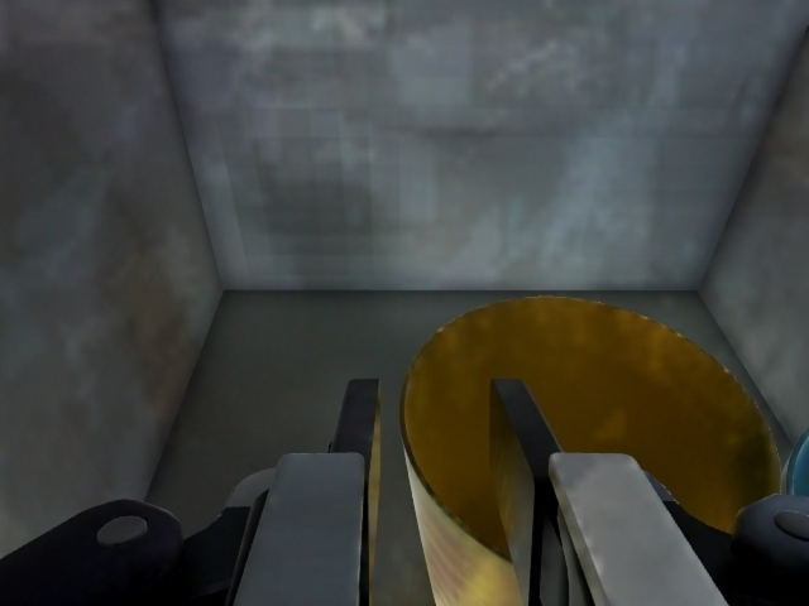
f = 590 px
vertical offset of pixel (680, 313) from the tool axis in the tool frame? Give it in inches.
The gripper should go 1.1 in down.

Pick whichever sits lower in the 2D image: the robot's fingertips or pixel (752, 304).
In the 2D image, the robot's fingertips appear lower than pixel (752, 304).

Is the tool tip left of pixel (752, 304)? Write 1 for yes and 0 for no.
1

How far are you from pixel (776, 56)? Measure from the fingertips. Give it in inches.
My estimate: 8.2 in.

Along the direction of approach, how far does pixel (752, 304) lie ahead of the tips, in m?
Approximately 0.134 m.

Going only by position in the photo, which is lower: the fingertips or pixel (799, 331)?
In the photo, the fingertips appear lower than pixel (799, 331).

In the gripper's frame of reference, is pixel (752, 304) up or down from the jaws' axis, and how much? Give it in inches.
Go 0.5 in down.

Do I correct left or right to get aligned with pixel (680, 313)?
For pixel (680, 313), it's right.

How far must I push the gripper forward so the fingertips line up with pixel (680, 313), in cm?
16.3 cm.

